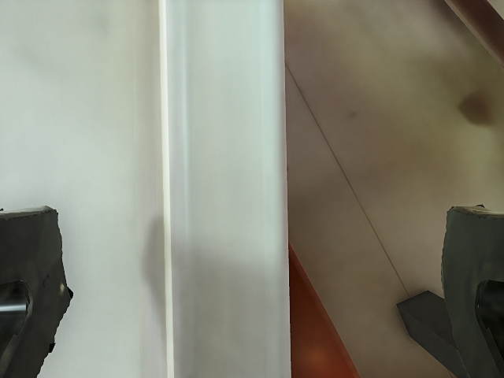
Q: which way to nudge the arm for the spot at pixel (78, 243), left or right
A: left
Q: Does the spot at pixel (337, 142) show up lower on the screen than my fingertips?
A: no
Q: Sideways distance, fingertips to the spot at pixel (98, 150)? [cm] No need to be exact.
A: left 3 cm
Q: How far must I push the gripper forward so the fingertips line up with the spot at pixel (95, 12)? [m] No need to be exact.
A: 0.04 m
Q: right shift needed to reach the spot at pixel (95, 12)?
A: no
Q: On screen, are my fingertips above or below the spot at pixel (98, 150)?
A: below
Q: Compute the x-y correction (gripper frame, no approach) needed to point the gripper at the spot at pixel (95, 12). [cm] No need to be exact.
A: left 3 cm and up 4 cm
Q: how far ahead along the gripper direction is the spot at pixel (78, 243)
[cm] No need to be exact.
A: 2 cm
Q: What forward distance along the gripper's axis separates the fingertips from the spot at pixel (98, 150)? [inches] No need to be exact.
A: 1 in
